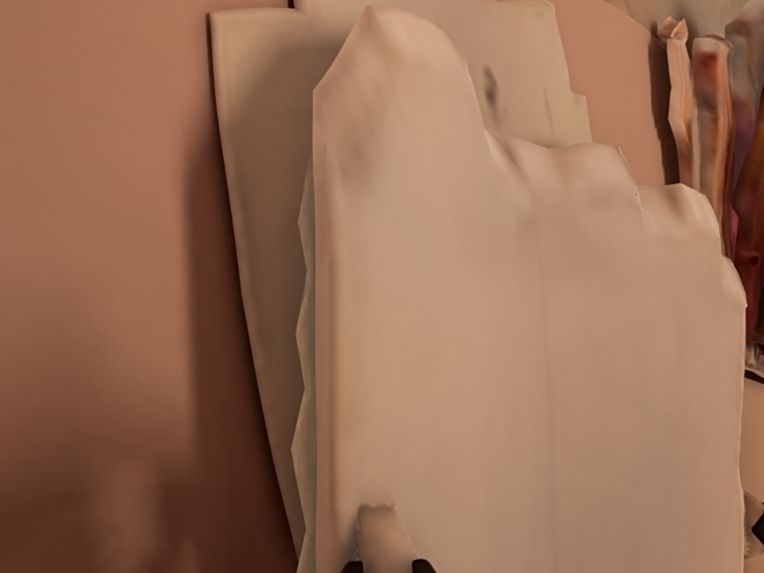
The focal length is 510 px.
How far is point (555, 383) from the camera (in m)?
0.17
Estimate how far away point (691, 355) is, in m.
0.23
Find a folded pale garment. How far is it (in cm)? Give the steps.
Position in the image: (721, 139)
Opposite edges: (700, 147), (734, 147)
Size in the image = 734 - 700 = 34 px
Physical size ≈ 2.4 cm
Distance from the camera = focal length × physical size / size in the image = 510 × 2.4 / 34 = 36.0 cm
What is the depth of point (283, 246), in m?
0.16
